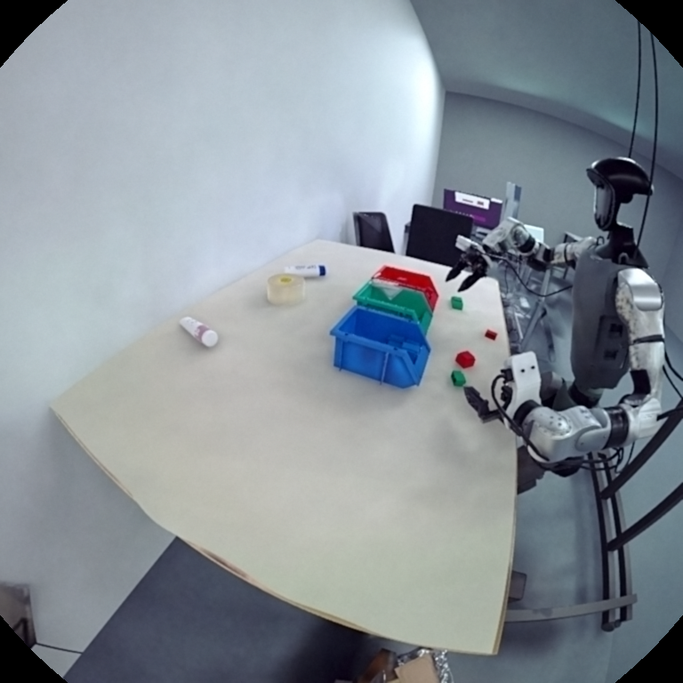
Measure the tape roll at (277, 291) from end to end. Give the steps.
True size ≈ 9.4 cm
Opposite edges: (267, 289), (303, 289)
Size in pixels = 303 - 267 = 36 px
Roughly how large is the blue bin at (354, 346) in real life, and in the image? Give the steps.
True size ≈ 19.2 cm
Opposite edges: (329, 333), (427, 361)
Size in pixels = sqrt((427 - 329)^2 + (361 - 333)^2) = 102 px
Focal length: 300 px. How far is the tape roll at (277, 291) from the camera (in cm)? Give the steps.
Distance = focal length * true size / size in pixels = 300 * 9.4 / 36 = 78.3 cm
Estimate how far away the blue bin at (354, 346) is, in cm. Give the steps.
Distance = focal length * true size / size in pixels = 300 * 19.2 / 102 = 56.5 cm
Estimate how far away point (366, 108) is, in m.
1.356
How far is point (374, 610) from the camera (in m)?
0.229
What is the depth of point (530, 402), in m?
0.366
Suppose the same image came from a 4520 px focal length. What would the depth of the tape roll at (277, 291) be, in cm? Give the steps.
Distance = focal length * true size / size in pixels = 4520 * 9.4 / 36 = 1180.2 cm
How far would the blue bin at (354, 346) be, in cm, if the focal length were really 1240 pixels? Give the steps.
Distance = focal length * true size / size in pixels = 1240 * 19.2 / 102 = 233.4 cm
